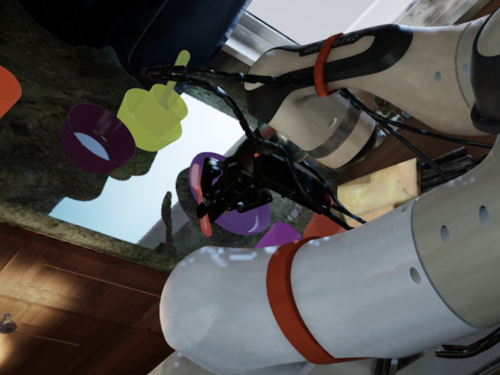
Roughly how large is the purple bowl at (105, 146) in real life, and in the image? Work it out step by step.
True span ≈ 11.5 cm
Edges: (68, 112), (121, 165)
Span in the image = sqrt((121 - 68)^2 + (165 - 112)^2) = 75 px
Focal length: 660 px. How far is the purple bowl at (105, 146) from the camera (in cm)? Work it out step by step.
Distance = focal length * true span / span in the image = 660 * 11.5 / 75 = 101.2 cm
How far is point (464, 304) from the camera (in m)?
0.452
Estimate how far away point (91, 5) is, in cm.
125.9
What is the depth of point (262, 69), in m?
0.784
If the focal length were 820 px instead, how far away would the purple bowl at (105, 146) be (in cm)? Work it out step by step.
Distance = focal length * true span / span in the image = 820 * 11.5 / 75 = 125.7 cm
